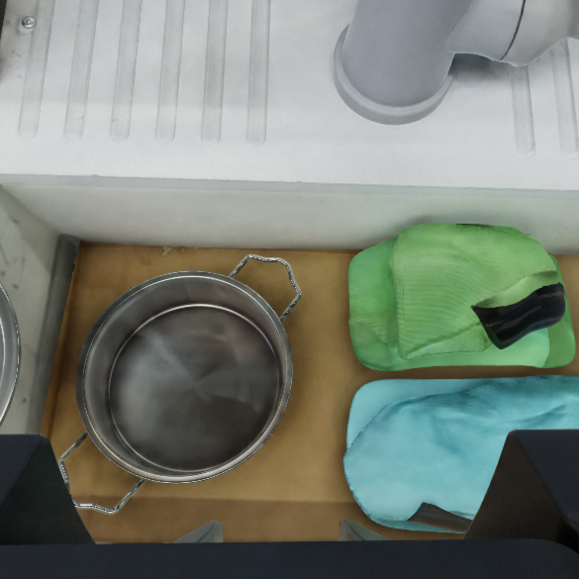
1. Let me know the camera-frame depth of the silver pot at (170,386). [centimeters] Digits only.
29.8
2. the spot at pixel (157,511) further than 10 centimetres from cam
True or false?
true
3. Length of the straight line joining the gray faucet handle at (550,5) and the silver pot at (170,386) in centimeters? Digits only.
23.1
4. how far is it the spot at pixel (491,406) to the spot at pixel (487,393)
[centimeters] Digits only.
1.0
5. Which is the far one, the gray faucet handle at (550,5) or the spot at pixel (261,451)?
spot at pixel (261,451)
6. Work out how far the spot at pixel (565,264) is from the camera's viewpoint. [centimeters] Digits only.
32.9
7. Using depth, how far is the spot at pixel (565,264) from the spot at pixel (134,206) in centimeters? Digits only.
23.7
